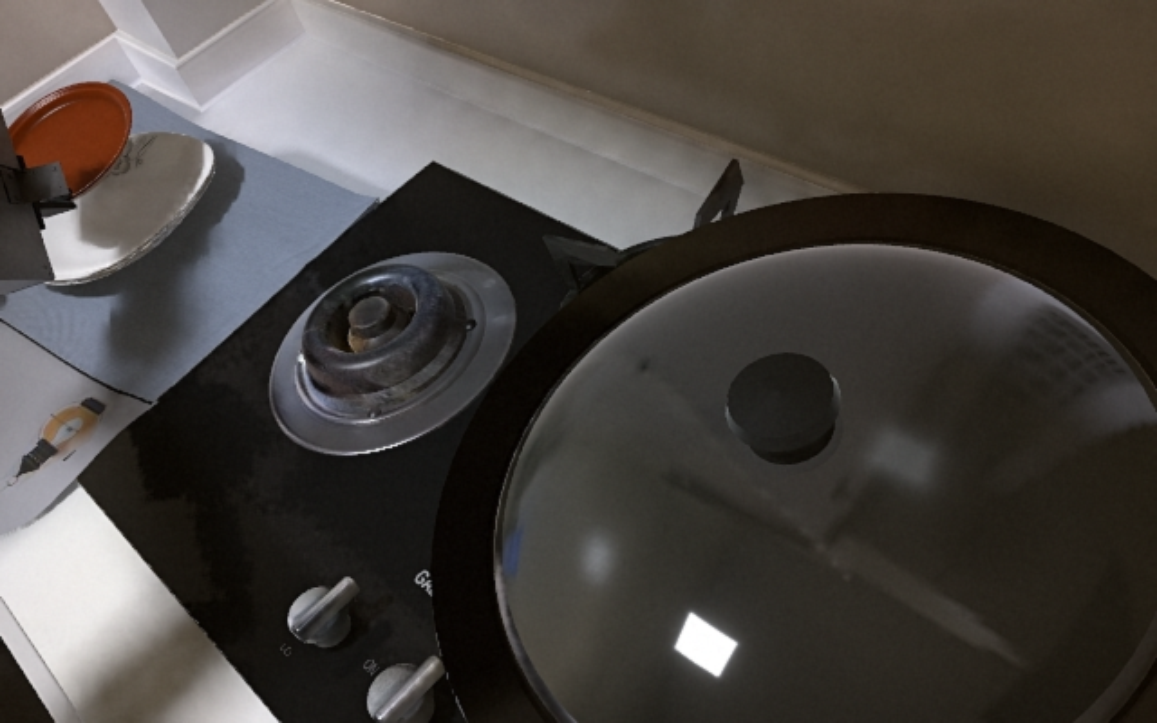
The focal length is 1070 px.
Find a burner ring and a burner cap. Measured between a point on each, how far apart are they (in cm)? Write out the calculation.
Burner ring: pixel (427, 335), depth ~ 78.5 cm
Burner cap: pixel (378, 313), depth ~ 80.4 cm
Offset in the image plane ~ 4.3 cm
Depth offset = 80.4 - 78.5 = 1.9 cm
Distance = sqrt(offset in the image plane**2 + depth offset**2) = sqrt(4.3**2 + 1.9**2) = 4.7 cm
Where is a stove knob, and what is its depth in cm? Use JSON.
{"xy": [310, 615], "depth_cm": 64.9}
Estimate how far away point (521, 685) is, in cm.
45.6
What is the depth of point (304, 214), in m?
0.998
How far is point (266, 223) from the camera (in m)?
1.005
